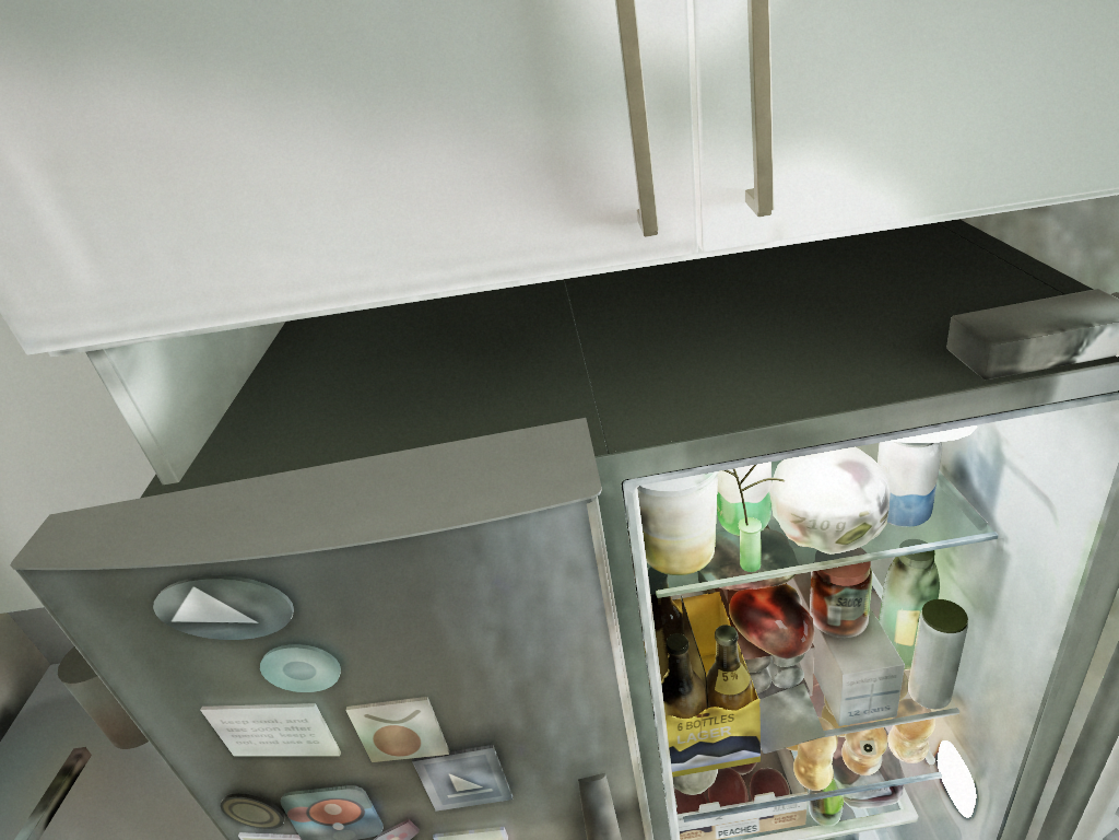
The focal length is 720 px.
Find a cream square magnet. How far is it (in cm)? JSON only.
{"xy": [420, 728], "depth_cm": 55.7}
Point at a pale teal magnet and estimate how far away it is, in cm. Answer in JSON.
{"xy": [311, 672], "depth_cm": 51.8}
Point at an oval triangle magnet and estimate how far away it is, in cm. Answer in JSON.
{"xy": [269, 607], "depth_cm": 48.3}
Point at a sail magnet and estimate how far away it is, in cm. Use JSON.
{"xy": [449, 791], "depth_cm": 60.4}
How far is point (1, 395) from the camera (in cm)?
83.4
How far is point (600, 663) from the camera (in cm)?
54.5
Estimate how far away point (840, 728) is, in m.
1.00
